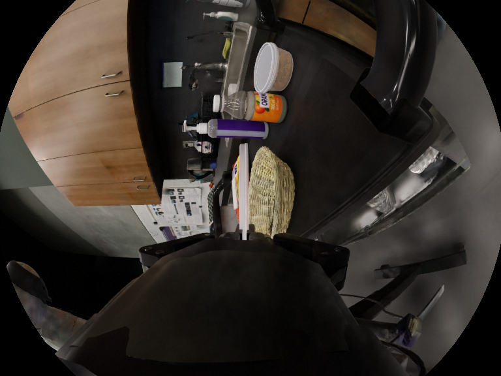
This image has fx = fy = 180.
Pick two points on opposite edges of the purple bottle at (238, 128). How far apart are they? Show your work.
Actual span ≈ 15.3 cm
Opposite edges: (206, 127), (268, 129)
Span in pixels = √((268 − 206)² + (129 − 127)²) = 62 px
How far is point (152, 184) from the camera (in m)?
1.261
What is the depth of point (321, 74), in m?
0.217
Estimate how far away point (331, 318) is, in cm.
1.9
